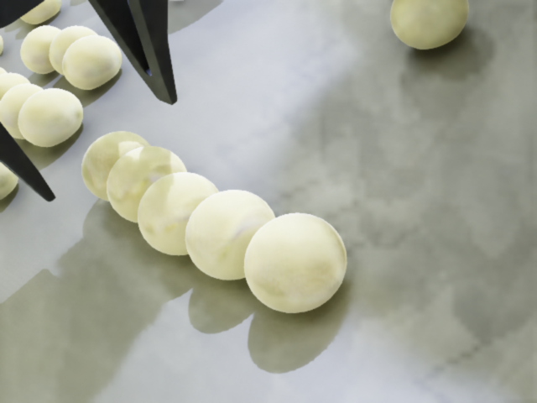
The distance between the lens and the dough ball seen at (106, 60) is 43.8 centimetres.
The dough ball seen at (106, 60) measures 3.4 centimetres across.
